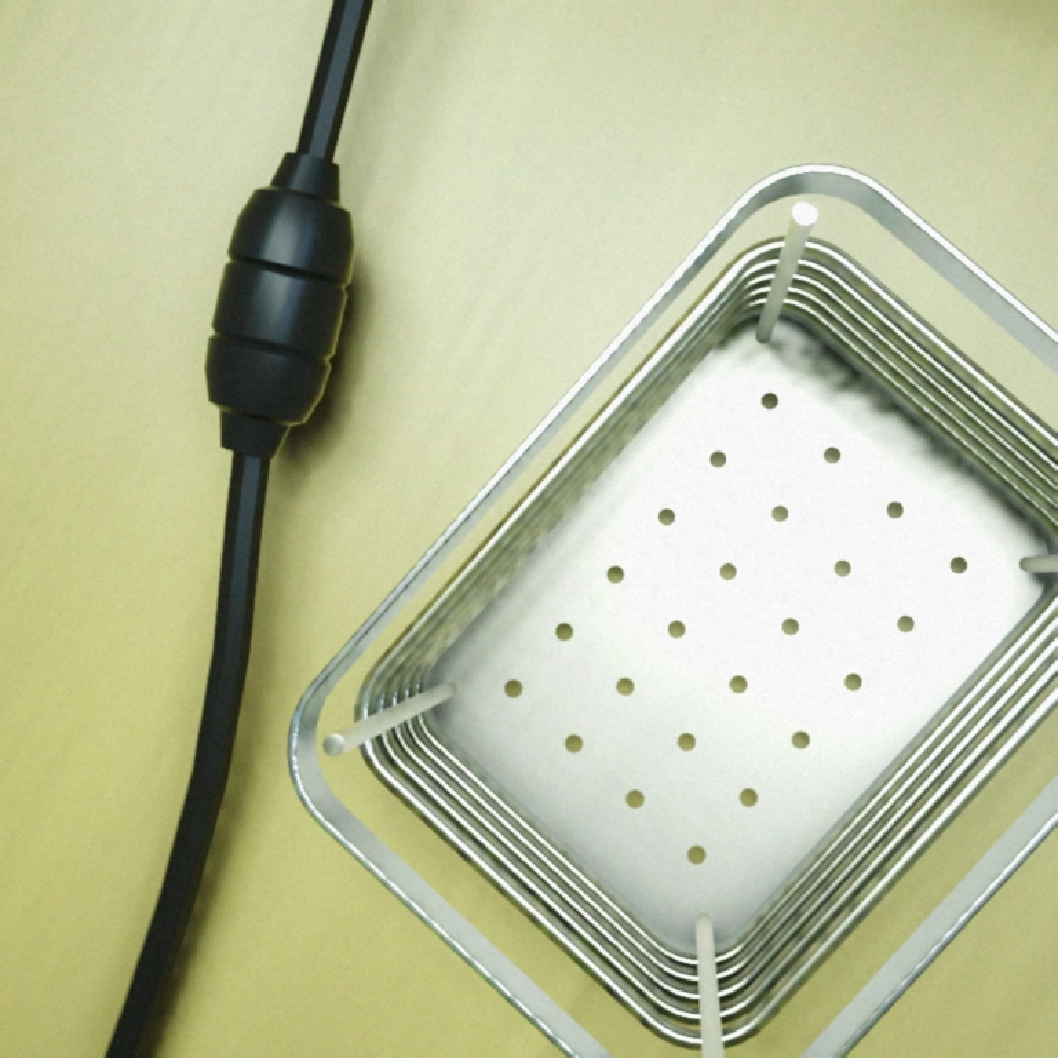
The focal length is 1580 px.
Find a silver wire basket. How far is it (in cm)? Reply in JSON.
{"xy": [453, 726], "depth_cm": 27.3}
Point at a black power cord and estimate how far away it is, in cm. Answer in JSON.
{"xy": [292, 272], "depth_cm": 24.9}
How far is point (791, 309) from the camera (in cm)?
25.5
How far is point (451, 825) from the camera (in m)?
0.215
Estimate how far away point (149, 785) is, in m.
0.288
